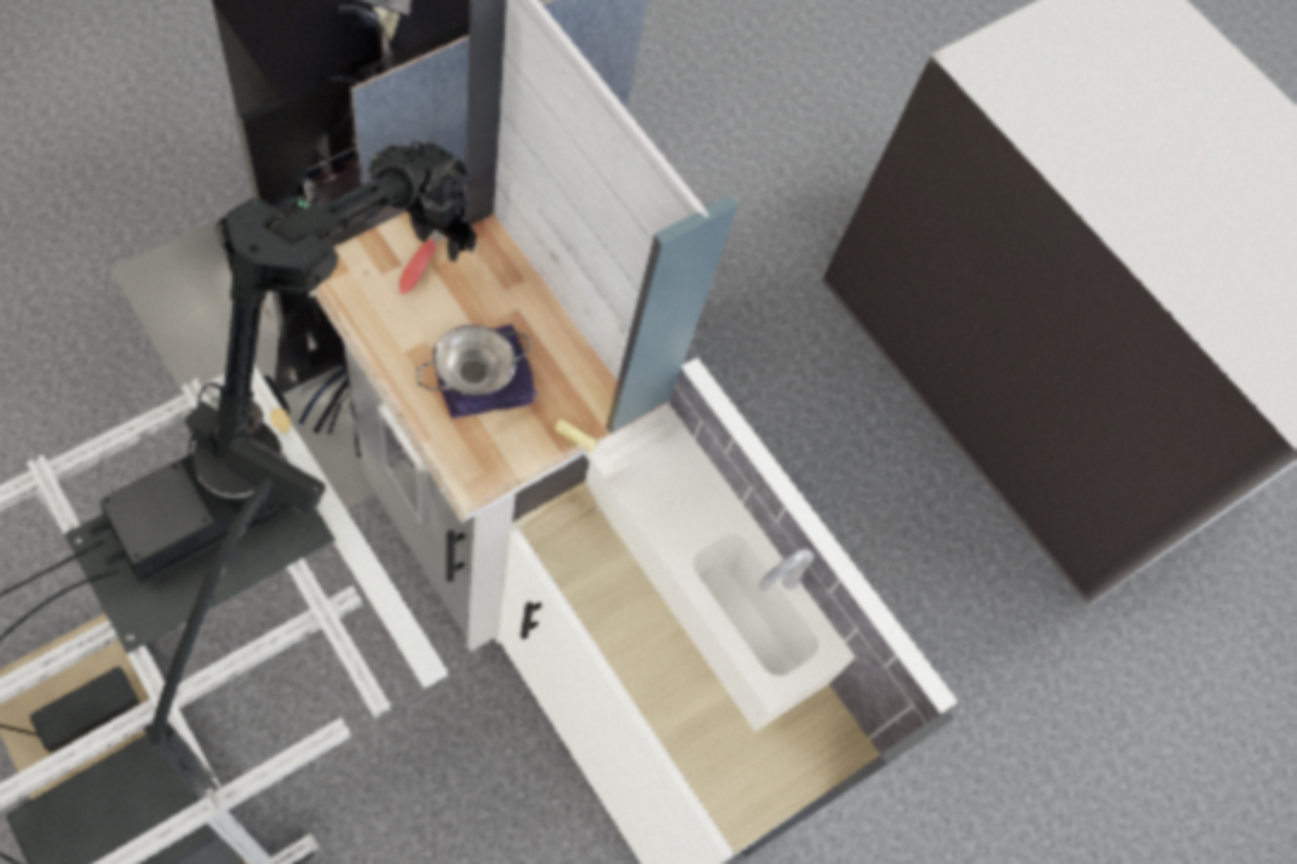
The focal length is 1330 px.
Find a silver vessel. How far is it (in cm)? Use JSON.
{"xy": [484, 372], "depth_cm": 159.7}
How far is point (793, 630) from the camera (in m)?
1.537
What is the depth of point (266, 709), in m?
2.021
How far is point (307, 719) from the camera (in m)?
2.019
